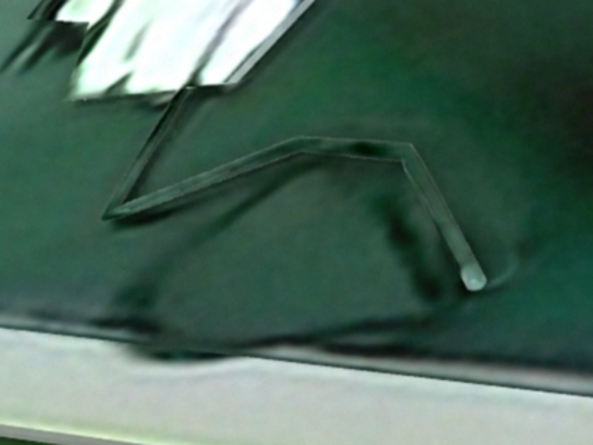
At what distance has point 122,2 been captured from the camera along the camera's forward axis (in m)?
0.433

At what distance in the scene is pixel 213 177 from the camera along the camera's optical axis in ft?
1.160

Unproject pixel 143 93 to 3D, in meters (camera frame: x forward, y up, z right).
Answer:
(0.396, 0.053, -0.062)

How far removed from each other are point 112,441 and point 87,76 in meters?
0.169

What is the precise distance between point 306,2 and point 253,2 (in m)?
0.023

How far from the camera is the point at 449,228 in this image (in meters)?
0.315

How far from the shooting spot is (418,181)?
33.2 cm

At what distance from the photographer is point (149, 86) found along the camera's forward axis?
392mm

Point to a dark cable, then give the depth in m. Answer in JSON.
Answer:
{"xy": [476, 278], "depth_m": 0.301}

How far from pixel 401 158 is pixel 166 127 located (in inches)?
3.77

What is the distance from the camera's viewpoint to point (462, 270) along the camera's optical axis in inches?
12.02

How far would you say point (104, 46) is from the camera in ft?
1.357

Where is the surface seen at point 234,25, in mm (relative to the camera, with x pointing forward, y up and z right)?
(408, 84, -26)

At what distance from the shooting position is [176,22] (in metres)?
0.416
